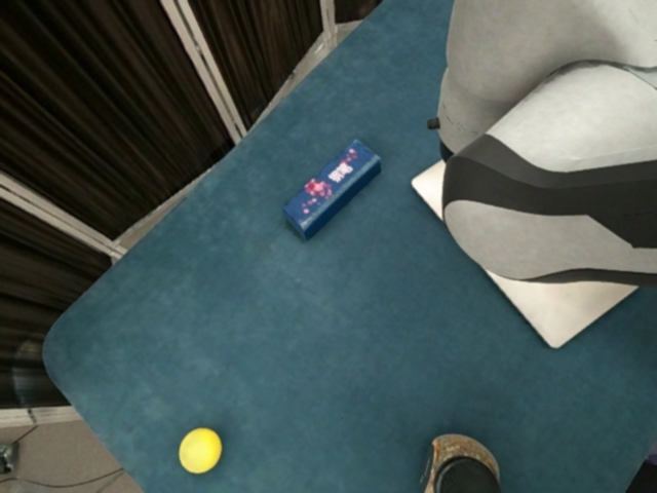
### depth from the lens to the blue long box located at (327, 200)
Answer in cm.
Seen from the camera, the blue long box located at (327, 200) lies at a depth of 60.8 cm.

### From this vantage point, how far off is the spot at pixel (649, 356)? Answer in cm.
The camera's distance to the spot at pixel (649, 356) comes out to 53.9 cm.

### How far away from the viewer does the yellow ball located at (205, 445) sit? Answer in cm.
The yellow ball located at (205, 445) sits 50.7 cm from the camera.

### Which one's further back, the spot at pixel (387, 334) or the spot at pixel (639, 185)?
In this photo, of the spot at pixel (387, 334) and the spot at pixel (639, 185), the more distant one is the spot at pixel (387, 334).

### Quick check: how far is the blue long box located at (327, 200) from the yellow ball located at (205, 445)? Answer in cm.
Measured in 3D, the distance from the blue long box located at (327, 200) to the yellow ball located at (205, 445) is 35.5 cm.

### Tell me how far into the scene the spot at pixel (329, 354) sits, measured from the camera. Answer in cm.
The spot at pixel (329, 354) appears at a camera distance of 57.3 cm.

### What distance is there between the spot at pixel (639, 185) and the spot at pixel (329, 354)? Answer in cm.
Straight-line distance, the spot at pixel (639, 185) to the spot at pixel (329, 354): 46.6 cm.

